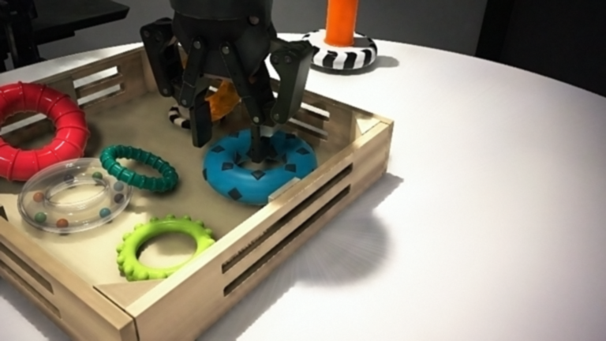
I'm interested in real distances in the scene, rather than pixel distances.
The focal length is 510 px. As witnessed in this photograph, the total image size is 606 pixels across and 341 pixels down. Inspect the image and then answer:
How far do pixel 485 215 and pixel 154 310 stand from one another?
27.6cm

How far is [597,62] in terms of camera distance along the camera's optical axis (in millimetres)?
1381

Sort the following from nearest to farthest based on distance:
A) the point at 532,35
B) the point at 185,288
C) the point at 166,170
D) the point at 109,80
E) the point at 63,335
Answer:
the point at 185,288 → the point at 63,335 → the point at 166,170 → the point at 109,80 → the point at 532,35

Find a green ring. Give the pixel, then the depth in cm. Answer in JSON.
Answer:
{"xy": [168, 170], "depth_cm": 43.0}

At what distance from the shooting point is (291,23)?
71.93 inches

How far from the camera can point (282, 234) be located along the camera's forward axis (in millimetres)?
343

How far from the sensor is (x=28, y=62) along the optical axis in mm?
753

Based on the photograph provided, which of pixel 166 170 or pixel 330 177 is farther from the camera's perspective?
pixel 166 170

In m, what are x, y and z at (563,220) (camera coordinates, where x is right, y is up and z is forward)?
(0.212, -0.041, 0.414)

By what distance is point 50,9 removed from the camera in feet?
2.740

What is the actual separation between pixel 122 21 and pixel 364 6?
2.802ft

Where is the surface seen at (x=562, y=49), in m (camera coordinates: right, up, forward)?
(0.788, 0.367, 1.540)

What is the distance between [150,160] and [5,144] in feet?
0.371

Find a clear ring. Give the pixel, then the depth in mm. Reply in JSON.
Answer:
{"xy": [85, 173], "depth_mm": 412}

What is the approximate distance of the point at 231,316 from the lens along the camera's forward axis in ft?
1.051

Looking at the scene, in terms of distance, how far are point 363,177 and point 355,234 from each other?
0.054 m

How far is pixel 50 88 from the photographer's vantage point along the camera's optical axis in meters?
0.447

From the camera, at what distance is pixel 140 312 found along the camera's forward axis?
0.254 metres

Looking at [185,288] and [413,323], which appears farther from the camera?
[413,323]
